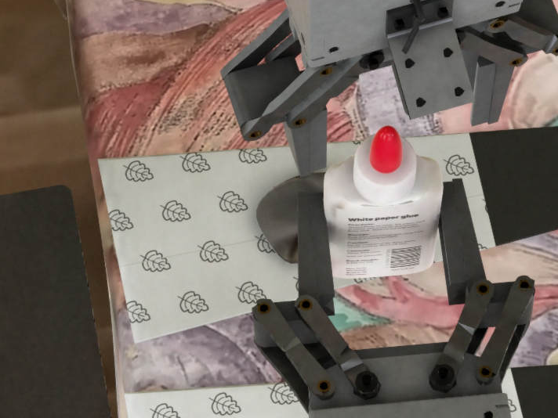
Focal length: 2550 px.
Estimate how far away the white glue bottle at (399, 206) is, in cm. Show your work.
Physical size ≈ 5.5 cm
Edge pixels: (323, 206), (441, 206)
Size in the image = 441 - 323 = 118 px
Distance from the camera = focal length · physical size / size in the image = 2550 · 5.5 / 118 = 118.9 cm
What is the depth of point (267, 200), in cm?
141.5
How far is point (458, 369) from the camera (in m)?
1.152
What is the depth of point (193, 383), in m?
1.378
